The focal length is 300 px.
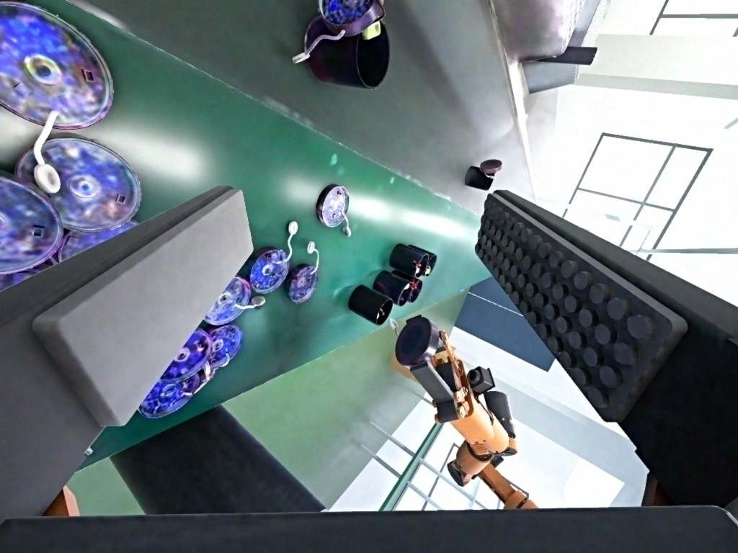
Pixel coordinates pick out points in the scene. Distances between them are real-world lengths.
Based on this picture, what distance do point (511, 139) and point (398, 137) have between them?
0.930m

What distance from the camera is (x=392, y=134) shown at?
20.45 inches

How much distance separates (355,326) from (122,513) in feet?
5.221

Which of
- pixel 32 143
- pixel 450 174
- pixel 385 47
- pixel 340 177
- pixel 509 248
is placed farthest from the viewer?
pixel 450 174

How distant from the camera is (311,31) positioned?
1.017 ft

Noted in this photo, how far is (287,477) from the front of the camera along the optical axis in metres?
0.430

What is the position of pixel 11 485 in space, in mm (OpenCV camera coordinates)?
(-39, 23, 33)

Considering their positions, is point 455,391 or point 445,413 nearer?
point 445,413

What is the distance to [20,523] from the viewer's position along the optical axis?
1.8cm

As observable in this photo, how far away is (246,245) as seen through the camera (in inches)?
3.62

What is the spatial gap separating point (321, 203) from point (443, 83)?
400 mm

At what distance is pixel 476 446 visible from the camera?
60.2cm

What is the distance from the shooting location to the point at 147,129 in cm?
23.1

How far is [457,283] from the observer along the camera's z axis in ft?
4.733

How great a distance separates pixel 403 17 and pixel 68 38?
16.12 inches

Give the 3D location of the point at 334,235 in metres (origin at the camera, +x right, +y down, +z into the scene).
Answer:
(-0.055, -0.067, 0.482)

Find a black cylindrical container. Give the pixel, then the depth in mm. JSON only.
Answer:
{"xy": [362, 297], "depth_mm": 595}

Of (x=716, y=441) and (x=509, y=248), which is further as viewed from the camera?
(x=509, y=248)
